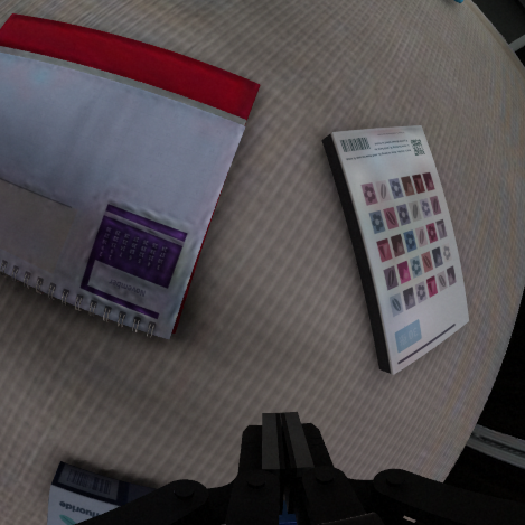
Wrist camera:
- how much further forward from the jaw tips to the white postcard box seen at (402, 218)
[cm]
- 9.6 cm.
- From the wrist camera view, how far is the spot at pixel (20, 172) from the fingertips? [cm]
- 18.5 cm.
- Compute the distance along the gripper's forward axis from the finger tips to the spot at pixel (339, 62). [cm]
- 11.8 cm.
- Say whether the white postcard box seen at (402, 218) is left of the gripper. Write 1 for yes and 0 for no.
- 0
- Forward distance along the gripper's pointing direction, fingertips to the spot at pixel (193, 451)? [cm]
- 6.1 cm.
